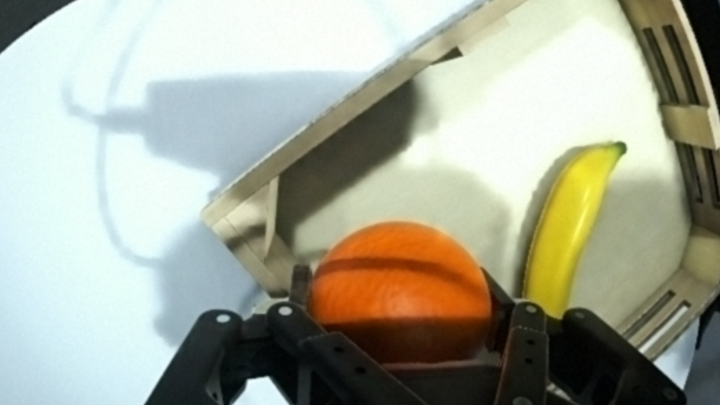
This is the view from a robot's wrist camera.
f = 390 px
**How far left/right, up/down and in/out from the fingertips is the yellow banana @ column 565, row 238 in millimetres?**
right 110, up 11 and forward 24

